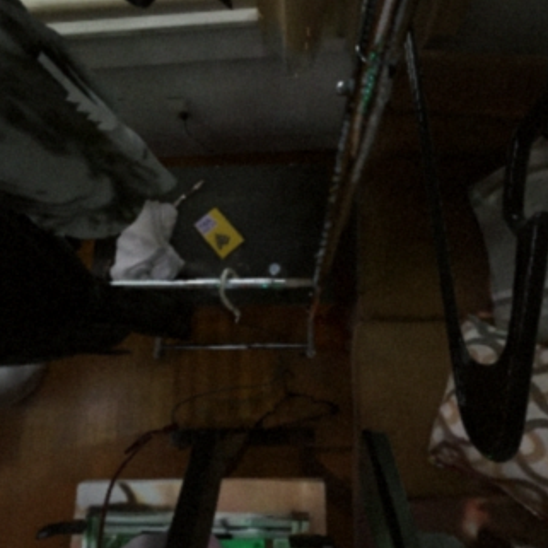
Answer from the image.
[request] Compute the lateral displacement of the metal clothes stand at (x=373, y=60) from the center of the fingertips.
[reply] Right 4.5 centimeters.
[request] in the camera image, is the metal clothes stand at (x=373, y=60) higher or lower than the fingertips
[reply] Higher.
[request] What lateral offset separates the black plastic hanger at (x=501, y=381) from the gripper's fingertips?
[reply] Right 8.5 centimeters.
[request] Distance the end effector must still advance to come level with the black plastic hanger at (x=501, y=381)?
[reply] 2.3 centimeters.
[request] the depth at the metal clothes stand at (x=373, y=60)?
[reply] 17.1 centimeters.
